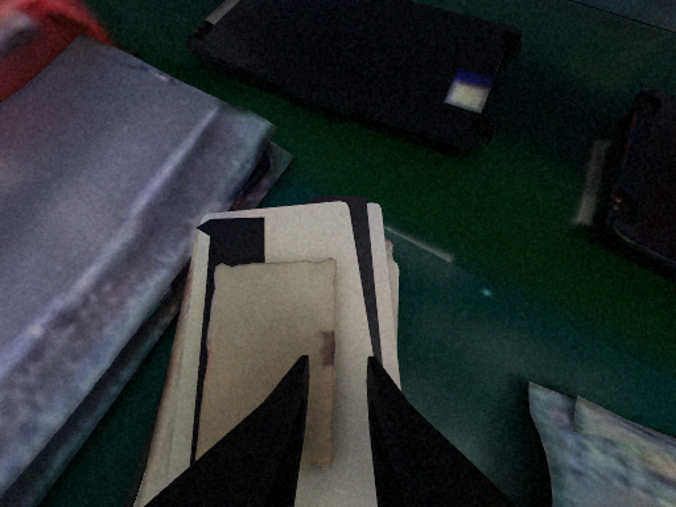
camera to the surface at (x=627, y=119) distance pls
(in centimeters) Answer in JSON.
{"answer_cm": 26.4}
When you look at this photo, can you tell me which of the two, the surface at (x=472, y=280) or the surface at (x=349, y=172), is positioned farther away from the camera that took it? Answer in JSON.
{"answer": "surface at (x=349, y=172)"}
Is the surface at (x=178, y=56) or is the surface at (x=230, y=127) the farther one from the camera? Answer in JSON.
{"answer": "surface at (x=178, y=56)"}
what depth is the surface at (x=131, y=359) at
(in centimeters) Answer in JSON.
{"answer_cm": 18.2}
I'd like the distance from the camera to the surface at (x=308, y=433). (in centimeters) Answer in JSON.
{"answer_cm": 13.0}
